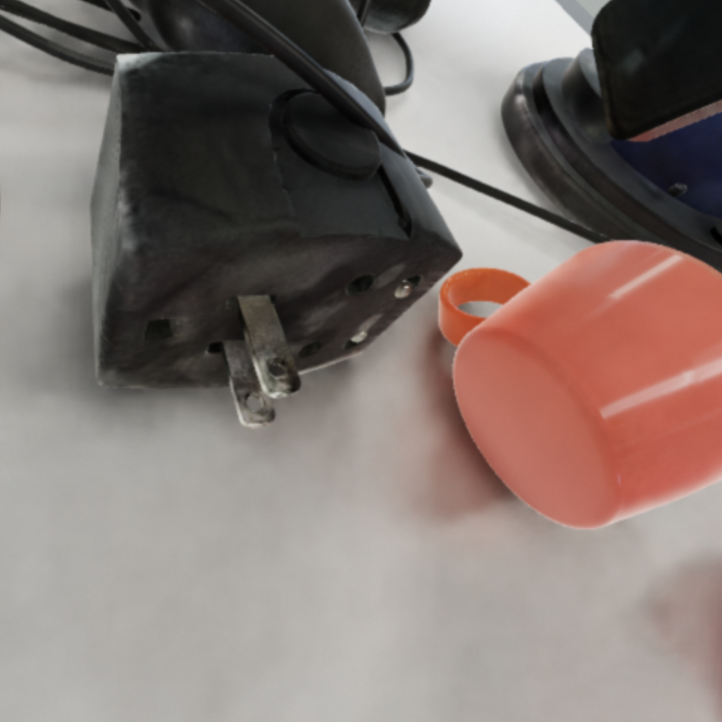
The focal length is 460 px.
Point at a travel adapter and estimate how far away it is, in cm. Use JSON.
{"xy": [279, 282], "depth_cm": 7.6}
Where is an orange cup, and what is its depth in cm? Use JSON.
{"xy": [554, 378], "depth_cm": 8.3}
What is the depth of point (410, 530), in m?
0.101
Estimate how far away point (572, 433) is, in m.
0.083
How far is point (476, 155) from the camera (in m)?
0.202
